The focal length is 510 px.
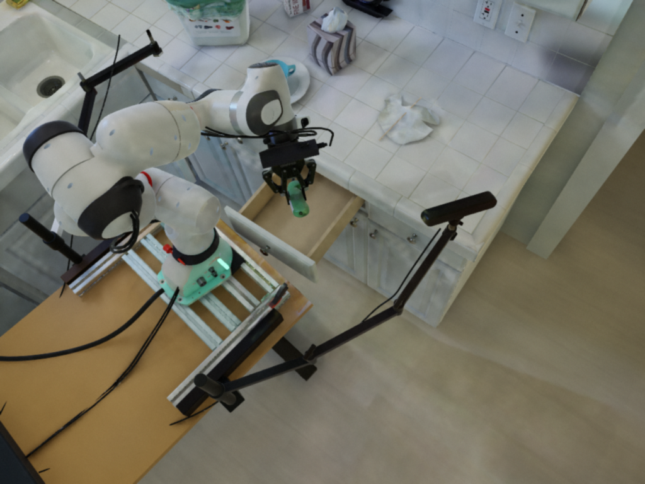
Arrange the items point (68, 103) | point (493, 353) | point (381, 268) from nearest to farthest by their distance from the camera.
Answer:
point (68, 103)
point (381, 268)
point (493, 353)

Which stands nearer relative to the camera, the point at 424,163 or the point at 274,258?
the point at 424,163

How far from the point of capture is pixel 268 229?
1628 mm

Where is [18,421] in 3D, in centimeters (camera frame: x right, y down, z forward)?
(-80.7, 47.6, 135.2)

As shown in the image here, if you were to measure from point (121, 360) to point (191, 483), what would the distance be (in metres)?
0.873

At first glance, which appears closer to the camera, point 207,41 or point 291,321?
point 291,321

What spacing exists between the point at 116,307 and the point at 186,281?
0.266m

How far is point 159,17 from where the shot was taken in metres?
1.824

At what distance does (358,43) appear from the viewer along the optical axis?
66.82 inches

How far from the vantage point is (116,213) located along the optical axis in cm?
81.2

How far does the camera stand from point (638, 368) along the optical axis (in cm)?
207.5

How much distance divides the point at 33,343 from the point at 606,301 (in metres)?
2.187

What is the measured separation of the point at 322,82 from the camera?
1.636m

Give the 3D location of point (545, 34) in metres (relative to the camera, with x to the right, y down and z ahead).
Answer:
(0.634, -0.590, 1.446)

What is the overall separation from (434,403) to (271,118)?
1.461m

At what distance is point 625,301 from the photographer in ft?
7.205

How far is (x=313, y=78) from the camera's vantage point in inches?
64.84

